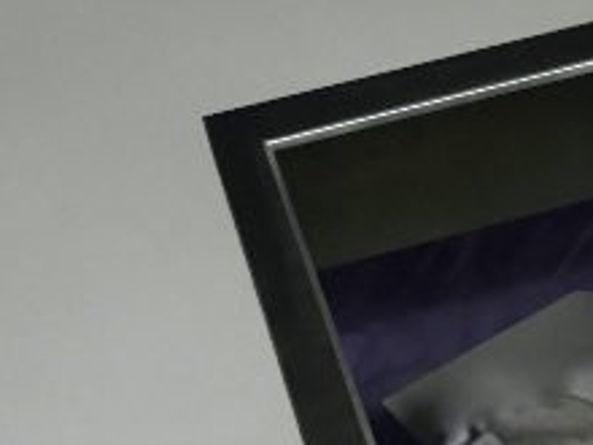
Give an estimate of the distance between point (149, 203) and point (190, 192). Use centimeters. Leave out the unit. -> 1.3
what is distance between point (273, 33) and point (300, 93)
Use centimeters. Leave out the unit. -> 3.0
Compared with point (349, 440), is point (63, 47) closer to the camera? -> No
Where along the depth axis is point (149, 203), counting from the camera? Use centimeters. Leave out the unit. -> 40.2
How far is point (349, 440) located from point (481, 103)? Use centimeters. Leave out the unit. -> 13.1
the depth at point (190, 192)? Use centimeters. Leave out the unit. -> 40.4
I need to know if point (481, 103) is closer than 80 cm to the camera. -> Yes
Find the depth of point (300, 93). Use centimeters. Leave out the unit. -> 42.4
